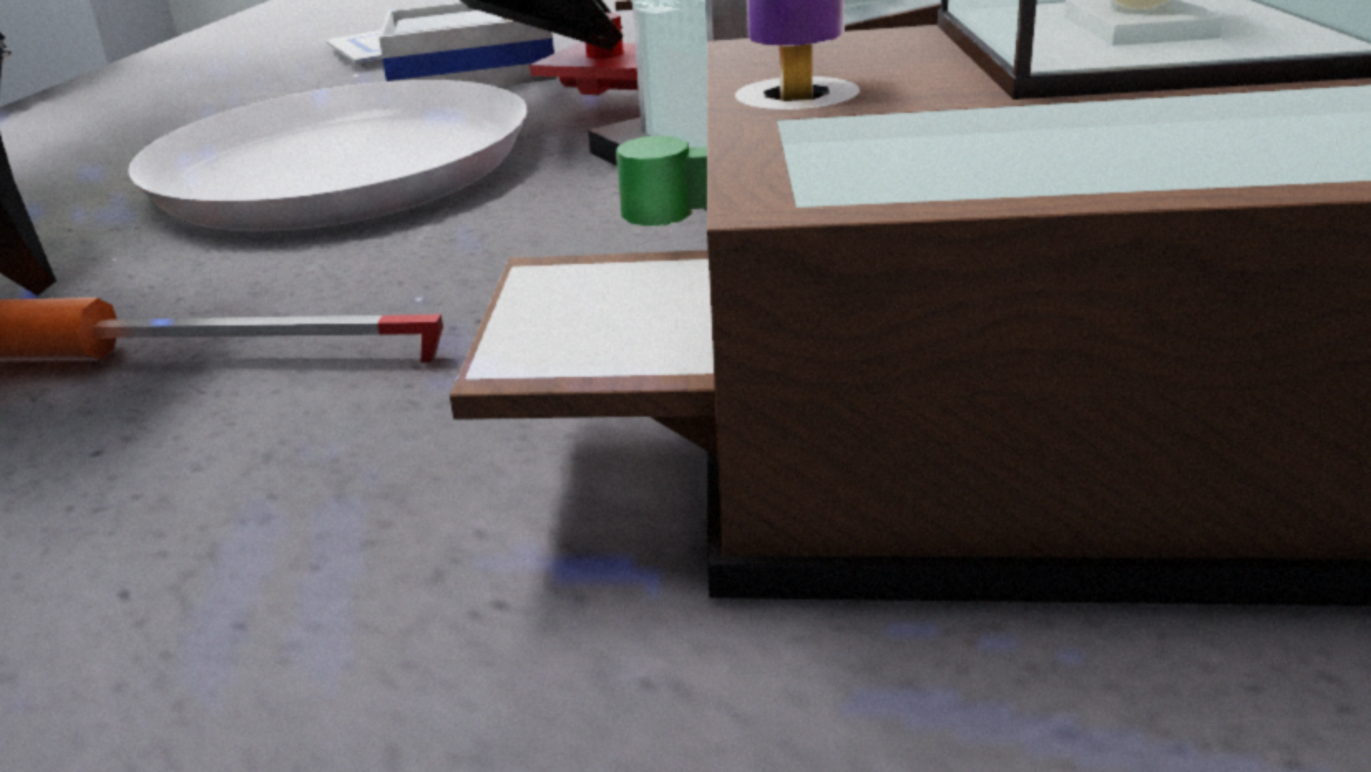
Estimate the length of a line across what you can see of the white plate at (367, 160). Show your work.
Real size ~ 18.4 cm
Edges: (139, 188), (522, 124)
Size in the image = sqrt((522 - 139)**2 + (188 - 124)**2) = 388 px
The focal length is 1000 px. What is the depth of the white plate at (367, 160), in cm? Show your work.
Depth = focal length * real size / size in the image = 1000 * 18.4 / 388 = 47.4 cm
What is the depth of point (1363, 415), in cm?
17.3
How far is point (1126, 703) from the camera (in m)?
0.172
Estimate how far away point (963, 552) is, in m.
0.195
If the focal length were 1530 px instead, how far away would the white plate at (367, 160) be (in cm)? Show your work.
Depth = focal length * real size / size in the image = 1530 * 18.4 / 388 = 72.6 cm
